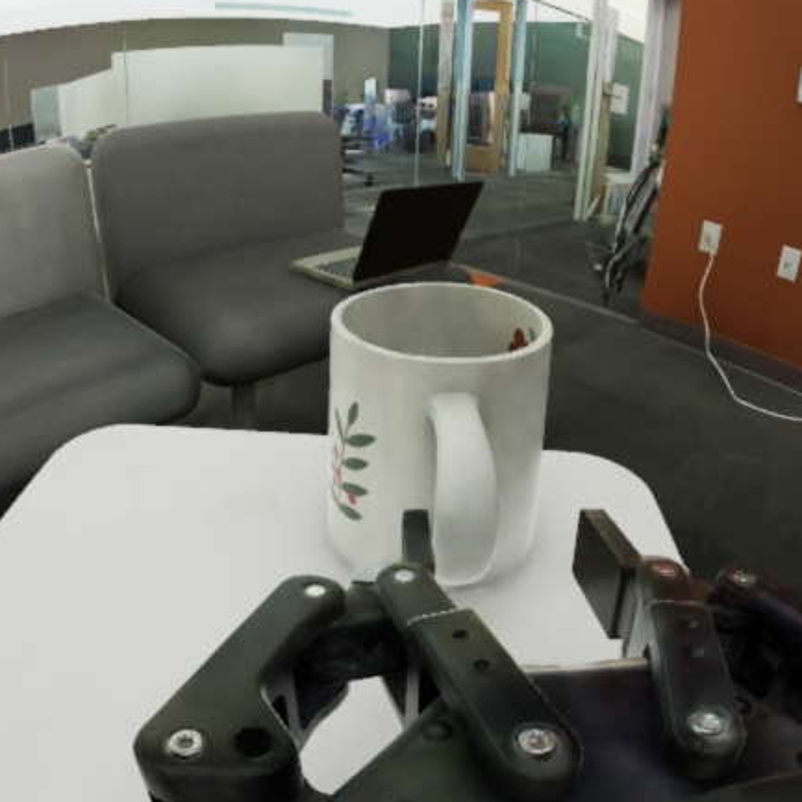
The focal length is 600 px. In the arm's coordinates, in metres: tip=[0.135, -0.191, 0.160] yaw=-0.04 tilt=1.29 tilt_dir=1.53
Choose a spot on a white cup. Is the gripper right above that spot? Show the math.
White cup: pixel (480, 382)
Spot straight below the gripper: (475, 679)
Gap right in the picture ≈ -0.003 m
Gap up in the picture ≈ 0.050 m
Picture right, in the arm's axes = (cos(yaw), sin(yaw)) = (cos(-0.04), sin(-0.04)) = (0.999, -0.040)
Picture up, in the arm's axes = (-sin(yaw), cos(yaw)) = (0.040, 0.999)
Move = gap right × picture right + gap up × picture up = -0.003 × (0.999, -0.040) + 0.050 × (0.040, 0.999) = (-0.001, 0.050) m
New position = tip + move = (0.135, -0.191) + (-0.001, 0.050) = (0.134, -0.141) m
Length of the move = √((-0.001)² + 0.050²) = 0.050 m
Lined up (within 0.02 m)? 0.050 ≥ 0.02, so no
